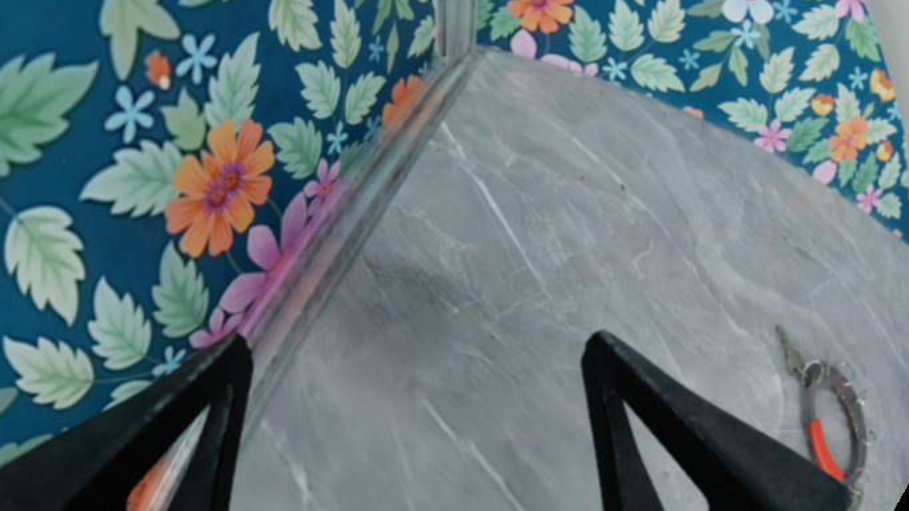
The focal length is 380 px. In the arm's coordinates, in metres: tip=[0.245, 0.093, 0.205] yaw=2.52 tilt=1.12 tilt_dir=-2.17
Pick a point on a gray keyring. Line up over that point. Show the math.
Gray keyring: at (812, 390)
Spot straight below the gripper: (426, 416)
Error right in the image ≈ 0.329 m
Error up in the image ≈ -0.041 m (as if seen from straight overhead; perspective puts the point's pixel above the landing spot)
Image right, in the arm's axes = (cos(yaw), sin(yaw)) = (cos(2.52), sin(2.52)) = (-0.813, 0.582)
Image up, in the arm's axes = (-sin(yaw), cos(yaw)) = (-0.582, -0.813)
Move = error right × image right + error up × image up = 0.329 × (-0.813, 0.582) + (-0.041) × (-0.582, -0.813) = (-0.244, 0.225) m
New position = tip + move = (0.245, 0.093) + (-0.244, 0.225) = (0.001, 0.318) m
Distance to move = √((-0.244)² + 0.225²) = 0.332 m
Already lined up (within 0.02 m)? 0.332 ≥ 0.02, so no
